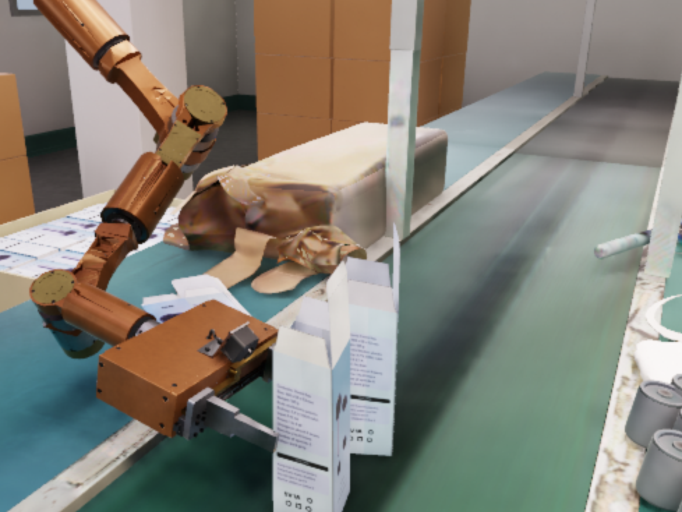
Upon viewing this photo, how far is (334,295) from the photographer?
549 millimetres

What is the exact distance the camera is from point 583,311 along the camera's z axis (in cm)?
107.3

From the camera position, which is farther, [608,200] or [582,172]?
[582,172]

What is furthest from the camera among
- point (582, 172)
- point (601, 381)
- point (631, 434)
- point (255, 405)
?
point (582, 172)

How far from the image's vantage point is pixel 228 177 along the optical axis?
1196 mm

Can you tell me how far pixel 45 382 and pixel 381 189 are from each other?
2.259 feet

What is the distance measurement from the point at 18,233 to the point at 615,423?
1.306 m

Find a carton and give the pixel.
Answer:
[314, 338]

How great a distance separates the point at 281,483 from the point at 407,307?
498mm

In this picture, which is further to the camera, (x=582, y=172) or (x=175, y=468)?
(x=582, y=172)

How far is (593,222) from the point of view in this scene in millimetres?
1518

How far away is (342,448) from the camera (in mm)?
616

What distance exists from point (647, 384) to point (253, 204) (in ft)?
2.170

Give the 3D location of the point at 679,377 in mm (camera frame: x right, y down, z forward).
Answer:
(353, 127, 757)

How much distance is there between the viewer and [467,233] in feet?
4.679

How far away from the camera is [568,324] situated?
3.376ft

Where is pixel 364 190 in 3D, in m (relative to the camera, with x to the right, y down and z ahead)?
(0.040, -0.110, 1.249)

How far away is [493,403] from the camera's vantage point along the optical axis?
2.681 feet
